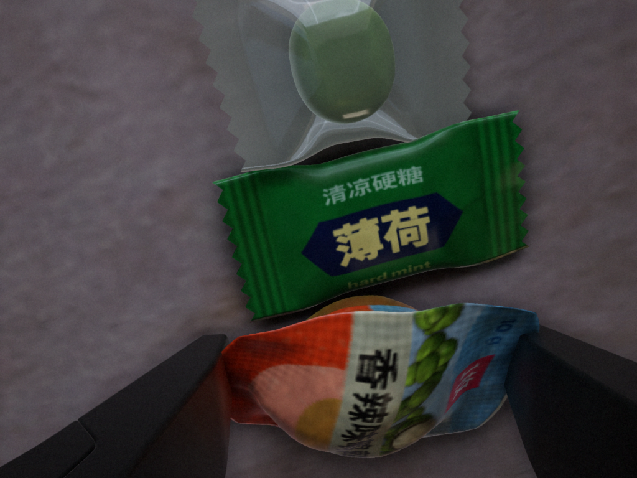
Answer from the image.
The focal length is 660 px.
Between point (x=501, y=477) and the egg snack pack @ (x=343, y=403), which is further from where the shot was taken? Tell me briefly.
Point (x=501, y=477), it's more distant.

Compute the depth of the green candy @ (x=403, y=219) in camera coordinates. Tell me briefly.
Approximately 10.2 centimeters.

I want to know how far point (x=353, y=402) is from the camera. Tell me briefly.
Estimated at 9.3 centimeters.

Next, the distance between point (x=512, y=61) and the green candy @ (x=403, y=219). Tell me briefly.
approx 2.9 centimeters

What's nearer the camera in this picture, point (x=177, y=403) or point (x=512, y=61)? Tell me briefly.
Point (x=177, y=403) is the nearer one.

